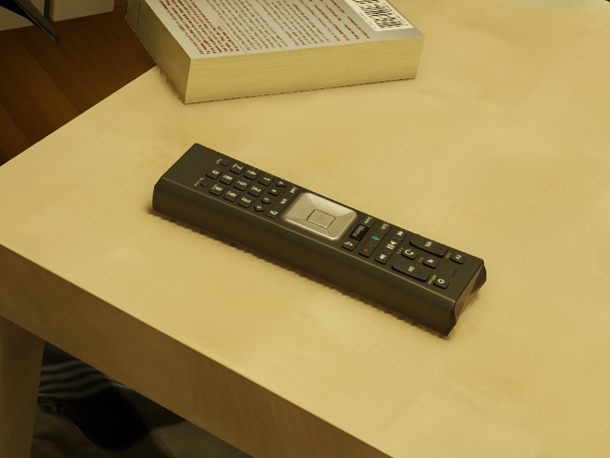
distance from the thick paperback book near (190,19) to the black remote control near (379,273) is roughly 0.26 metres
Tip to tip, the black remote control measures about 0.19 metres.
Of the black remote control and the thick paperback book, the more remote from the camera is the thick paperback book.
